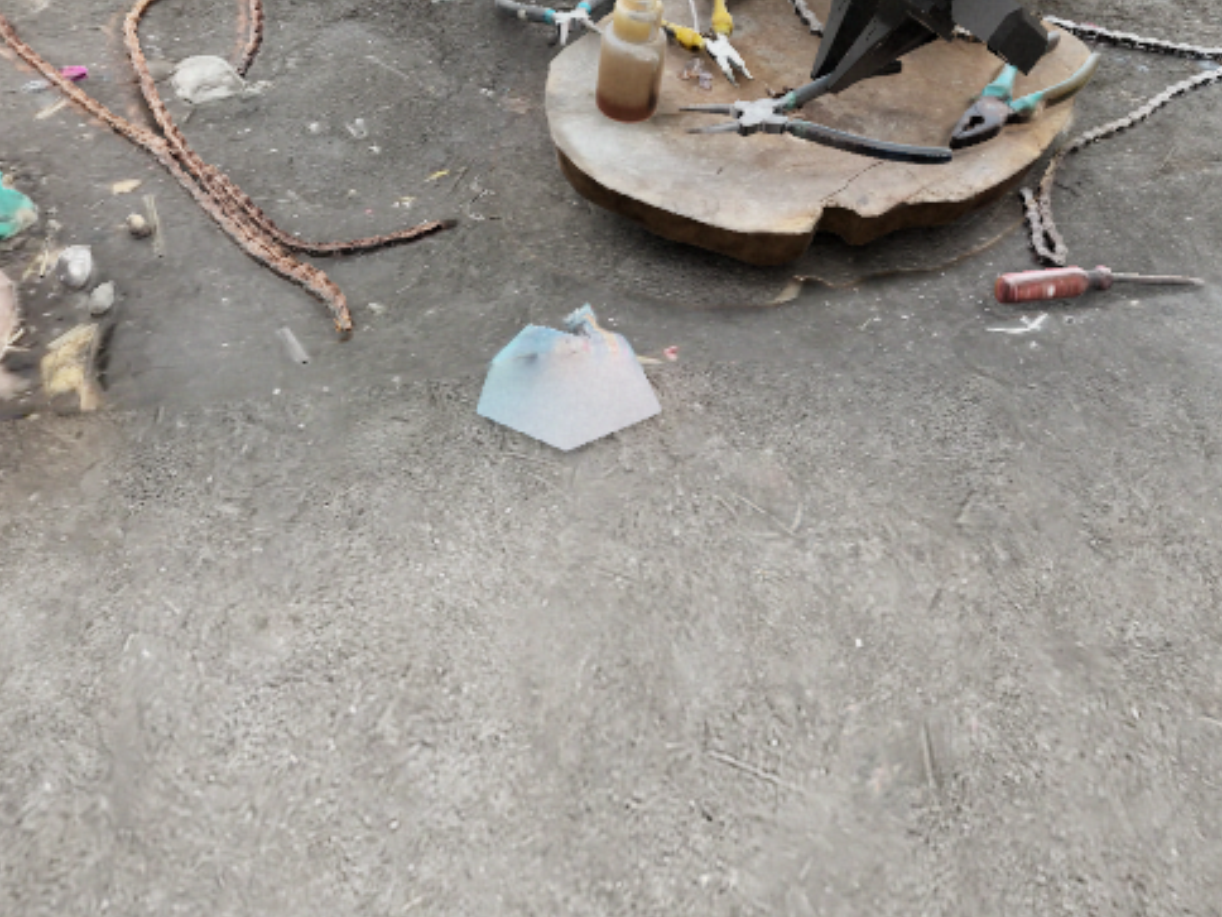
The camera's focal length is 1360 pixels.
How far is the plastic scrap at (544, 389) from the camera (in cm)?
81.8
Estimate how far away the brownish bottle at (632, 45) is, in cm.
85.0
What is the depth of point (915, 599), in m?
0.703
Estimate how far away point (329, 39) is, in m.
1.003
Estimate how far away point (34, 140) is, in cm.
91.1
